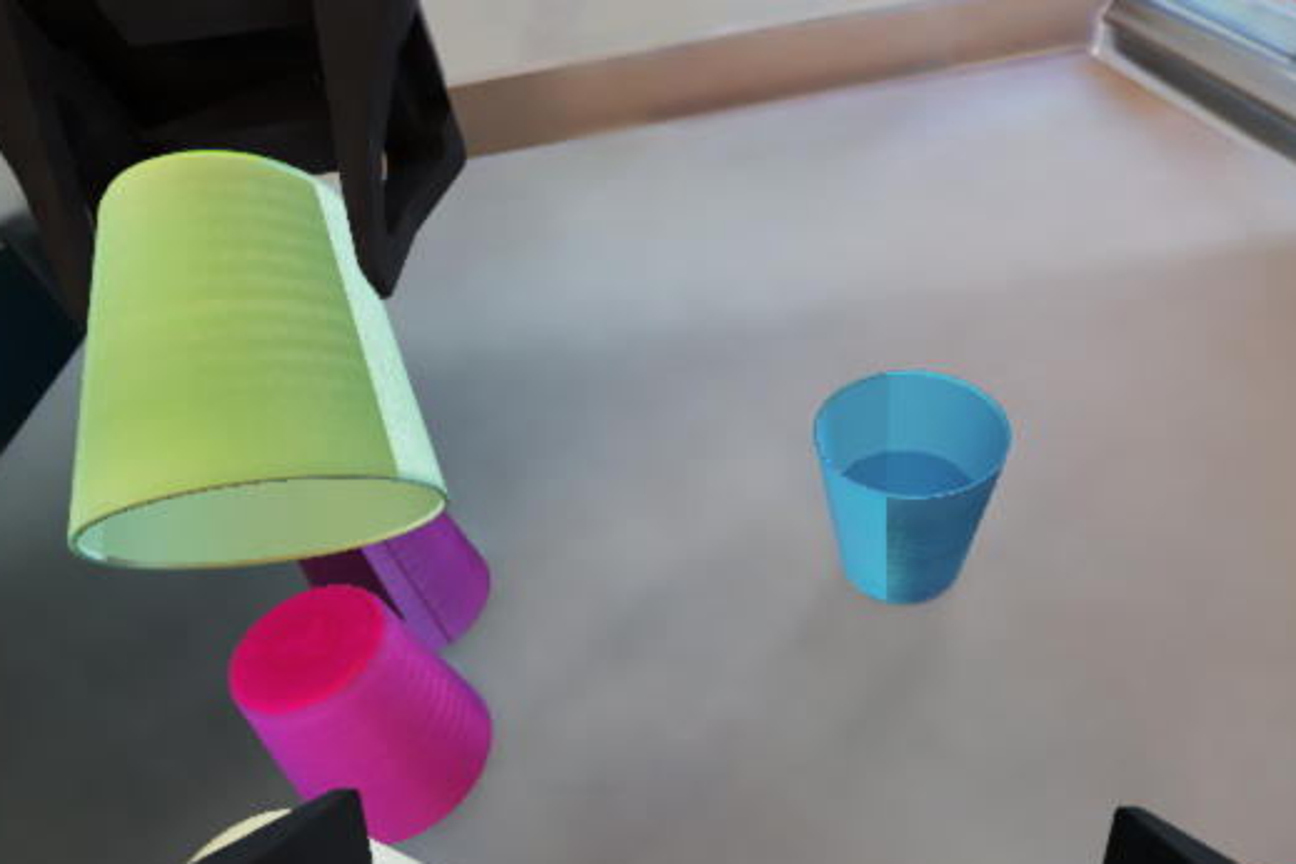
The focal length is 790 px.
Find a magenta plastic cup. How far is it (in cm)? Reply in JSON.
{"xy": [293, 687], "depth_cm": 25.7}
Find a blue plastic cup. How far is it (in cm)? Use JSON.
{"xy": [917, 535], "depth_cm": 30.3}
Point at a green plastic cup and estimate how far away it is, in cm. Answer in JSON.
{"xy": [275, 450], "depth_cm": 15.4}
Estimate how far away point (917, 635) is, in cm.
34.2
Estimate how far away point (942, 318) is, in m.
0.50
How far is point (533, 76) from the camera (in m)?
0.74
